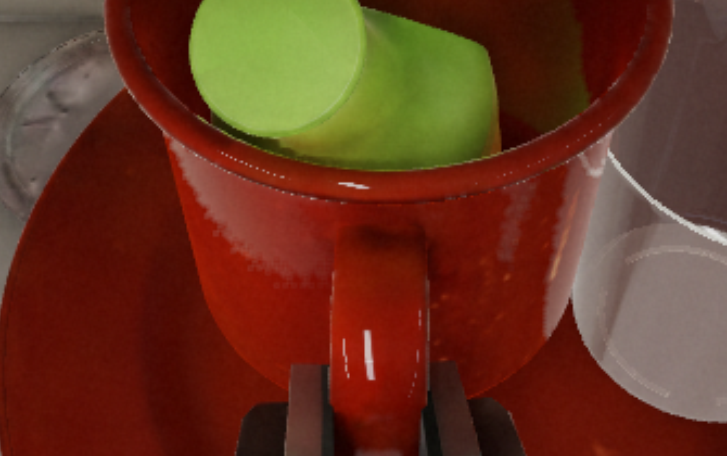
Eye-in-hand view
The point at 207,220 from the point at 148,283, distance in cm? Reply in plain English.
About 12 centimetres apart.
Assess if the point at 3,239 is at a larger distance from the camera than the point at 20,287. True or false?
true
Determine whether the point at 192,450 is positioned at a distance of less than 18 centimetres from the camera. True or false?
false
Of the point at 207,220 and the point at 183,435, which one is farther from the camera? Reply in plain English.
The point at 183,435 lies farther out.
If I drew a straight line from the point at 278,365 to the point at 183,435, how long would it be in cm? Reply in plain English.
Around 7 centimetres, point to point.
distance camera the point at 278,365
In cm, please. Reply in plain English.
I'd estimate 19 centimetres.
